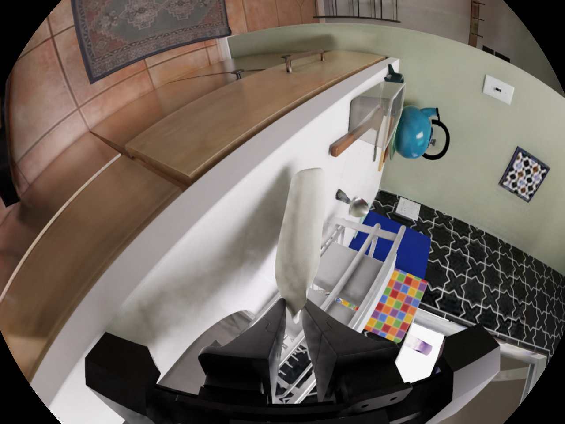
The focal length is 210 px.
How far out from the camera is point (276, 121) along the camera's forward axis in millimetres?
193

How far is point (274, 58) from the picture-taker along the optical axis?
0.62m

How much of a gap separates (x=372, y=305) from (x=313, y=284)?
15.1cm

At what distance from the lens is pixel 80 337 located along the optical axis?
0.07 metres

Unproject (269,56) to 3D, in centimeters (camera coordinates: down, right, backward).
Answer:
(-64.5, -5.2, -70.9)

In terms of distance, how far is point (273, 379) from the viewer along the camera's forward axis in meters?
0.08

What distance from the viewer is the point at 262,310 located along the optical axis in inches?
9.62

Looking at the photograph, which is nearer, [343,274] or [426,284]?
[343,274]

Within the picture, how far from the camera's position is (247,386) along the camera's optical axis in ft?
0.21

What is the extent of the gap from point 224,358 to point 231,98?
0.32 metres

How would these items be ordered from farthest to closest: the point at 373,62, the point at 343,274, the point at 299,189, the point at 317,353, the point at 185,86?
the point at 185,86 → the point at 373,62 → the point at 343,274 → the point at 299,189 → the point at 317,353

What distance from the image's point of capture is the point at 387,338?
1.777 feet

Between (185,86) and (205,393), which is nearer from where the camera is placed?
(205,393)

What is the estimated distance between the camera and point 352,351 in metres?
0.07

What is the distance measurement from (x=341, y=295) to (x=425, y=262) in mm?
619

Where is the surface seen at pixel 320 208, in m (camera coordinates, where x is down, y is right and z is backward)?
(-0.002, 0.025, -0.135)

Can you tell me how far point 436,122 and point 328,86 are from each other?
0.53 meters
